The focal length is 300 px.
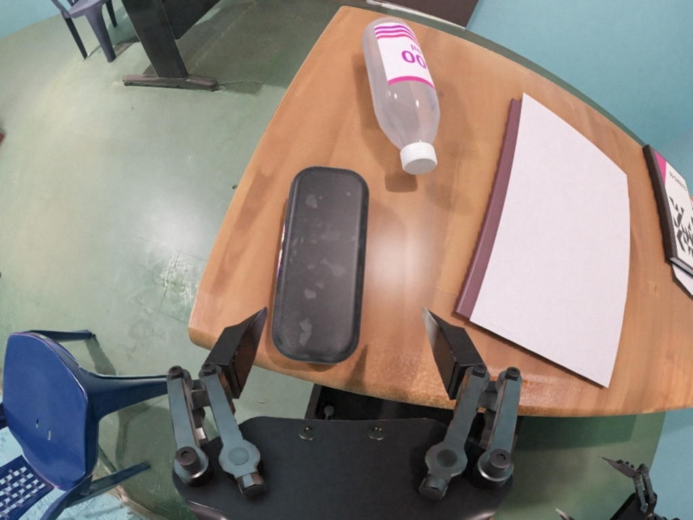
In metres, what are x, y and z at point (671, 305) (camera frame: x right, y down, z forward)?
(0.533, 0.074, 0.282)

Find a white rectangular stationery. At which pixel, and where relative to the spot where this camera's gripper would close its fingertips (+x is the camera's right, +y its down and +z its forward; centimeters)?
(565,277), offset (22.9, -0.9, 8.5)

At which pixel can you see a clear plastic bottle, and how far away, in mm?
(411, 114), 227 mm

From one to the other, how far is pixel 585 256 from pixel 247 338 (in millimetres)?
344

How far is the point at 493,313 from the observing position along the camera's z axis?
9.44 inches

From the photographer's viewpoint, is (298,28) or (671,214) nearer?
(671,214)

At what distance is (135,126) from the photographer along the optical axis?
105.3cm

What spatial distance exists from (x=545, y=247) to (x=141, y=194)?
4.158 ft

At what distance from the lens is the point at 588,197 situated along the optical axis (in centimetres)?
28.8

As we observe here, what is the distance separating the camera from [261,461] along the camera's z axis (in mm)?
63

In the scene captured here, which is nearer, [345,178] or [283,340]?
[283,340]

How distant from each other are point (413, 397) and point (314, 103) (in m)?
0.297

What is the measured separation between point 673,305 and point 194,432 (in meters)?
0.621

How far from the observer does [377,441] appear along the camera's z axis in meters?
0.075

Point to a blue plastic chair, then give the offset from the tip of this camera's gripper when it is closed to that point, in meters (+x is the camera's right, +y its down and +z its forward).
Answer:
[88, 397], offset (-0.572, 0.278, 0.275)

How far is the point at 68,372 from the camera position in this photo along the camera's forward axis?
0.447 meters

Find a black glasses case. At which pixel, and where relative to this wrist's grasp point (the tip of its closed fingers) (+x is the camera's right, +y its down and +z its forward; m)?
(317, 313), offset (-0.019, 0.010, 0.029)

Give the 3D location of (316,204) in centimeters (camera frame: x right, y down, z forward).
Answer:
(-2.2, -4.1, 21.9)

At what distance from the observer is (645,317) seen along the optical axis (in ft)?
0.885

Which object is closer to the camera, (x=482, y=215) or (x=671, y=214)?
(x=482, y=215)

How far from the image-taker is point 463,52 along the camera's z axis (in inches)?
13.30
